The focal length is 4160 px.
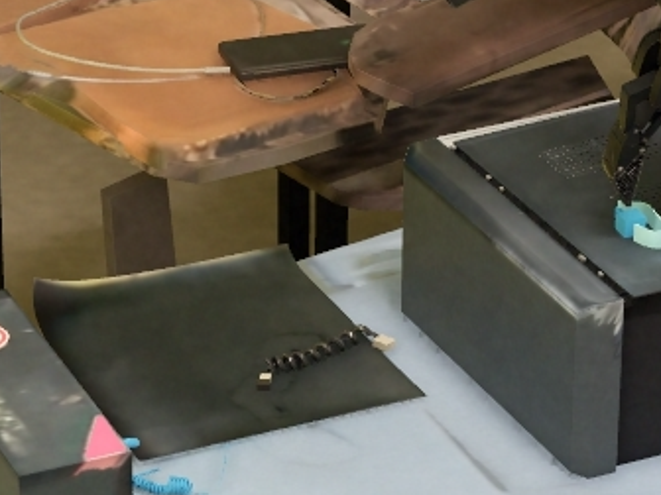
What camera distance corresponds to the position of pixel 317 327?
3779mm

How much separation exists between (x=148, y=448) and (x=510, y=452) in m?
0.312

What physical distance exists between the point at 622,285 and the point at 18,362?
0.512m

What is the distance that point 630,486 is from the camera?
3.537 meters

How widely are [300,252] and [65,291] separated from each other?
1476 millimetres

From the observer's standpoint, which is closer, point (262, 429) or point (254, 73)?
point (262, 429)

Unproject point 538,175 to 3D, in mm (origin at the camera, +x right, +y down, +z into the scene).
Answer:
(183, -63, 3675)

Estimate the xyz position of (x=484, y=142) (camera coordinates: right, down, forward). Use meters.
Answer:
(0.139, -0.094, 3.734)

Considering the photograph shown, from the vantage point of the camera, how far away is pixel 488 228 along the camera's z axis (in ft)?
11.831

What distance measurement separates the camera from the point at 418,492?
11.567 ft

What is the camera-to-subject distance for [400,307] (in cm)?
381.9

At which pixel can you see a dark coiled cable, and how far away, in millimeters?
(390,344), 3741 millimeters

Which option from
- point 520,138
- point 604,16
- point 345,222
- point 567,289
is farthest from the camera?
point 345,222

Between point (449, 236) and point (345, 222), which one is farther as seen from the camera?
point (345, 222)

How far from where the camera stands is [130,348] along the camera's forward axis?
12.269 feet

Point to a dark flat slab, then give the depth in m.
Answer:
[286, 57], 4.247 m

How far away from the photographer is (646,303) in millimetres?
3503

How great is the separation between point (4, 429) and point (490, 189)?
22.28 inches

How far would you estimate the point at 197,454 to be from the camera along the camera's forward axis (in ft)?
11.741
